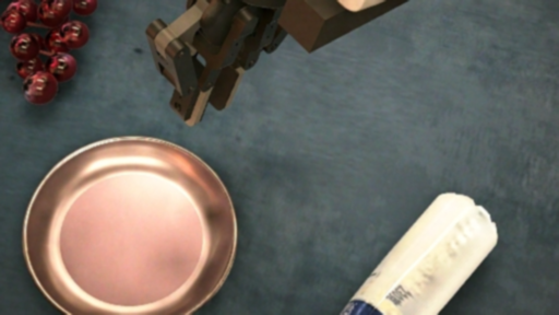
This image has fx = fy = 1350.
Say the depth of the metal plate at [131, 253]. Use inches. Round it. 35 inches
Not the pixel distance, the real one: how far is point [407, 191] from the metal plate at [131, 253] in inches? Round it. 8 inches
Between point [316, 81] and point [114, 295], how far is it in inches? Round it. 8 inches
